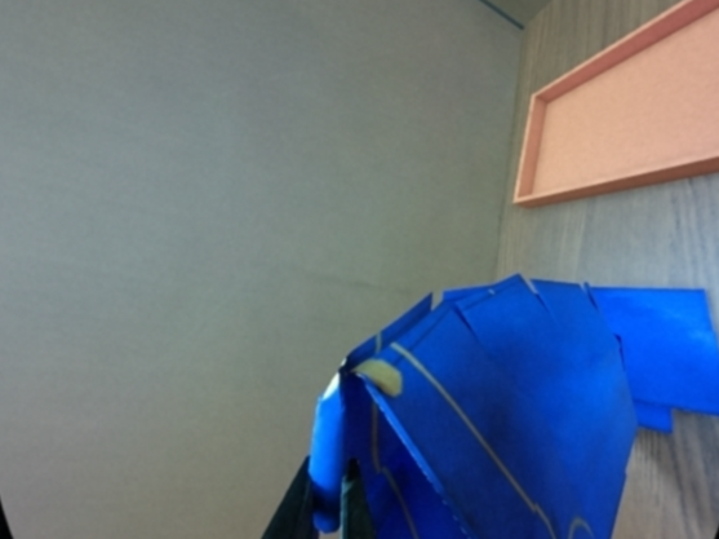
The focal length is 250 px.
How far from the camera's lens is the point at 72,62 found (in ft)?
1.015

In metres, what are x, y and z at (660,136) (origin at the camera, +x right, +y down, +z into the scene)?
(0.393, -0.176, 0.323)

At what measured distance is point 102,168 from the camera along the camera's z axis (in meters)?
0.321

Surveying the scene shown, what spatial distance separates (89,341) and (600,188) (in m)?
0.711

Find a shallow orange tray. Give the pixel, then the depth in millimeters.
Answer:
(634,88), 357 millimeters

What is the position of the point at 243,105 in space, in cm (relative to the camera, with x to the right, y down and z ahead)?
(-18.0, -25.6, 37.7)

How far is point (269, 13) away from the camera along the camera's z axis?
390 mm

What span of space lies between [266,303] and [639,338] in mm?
466

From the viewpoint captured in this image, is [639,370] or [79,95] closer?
[639,370]

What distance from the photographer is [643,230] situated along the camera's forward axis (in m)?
0.328

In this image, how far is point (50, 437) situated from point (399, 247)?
0.519 m

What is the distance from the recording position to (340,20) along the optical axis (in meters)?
0.431

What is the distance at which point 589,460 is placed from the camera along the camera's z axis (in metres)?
0.157

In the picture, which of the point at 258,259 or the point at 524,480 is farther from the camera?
the point at 258,259

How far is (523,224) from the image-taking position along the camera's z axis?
0.491 m

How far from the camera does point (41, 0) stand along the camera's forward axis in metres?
0.299

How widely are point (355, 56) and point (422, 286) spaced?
440 mm

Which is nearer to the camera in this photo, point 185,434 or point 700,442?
point 700,442

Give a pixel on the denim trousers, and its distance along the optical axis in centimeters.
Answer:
[460, 388], 12.0 centimeters
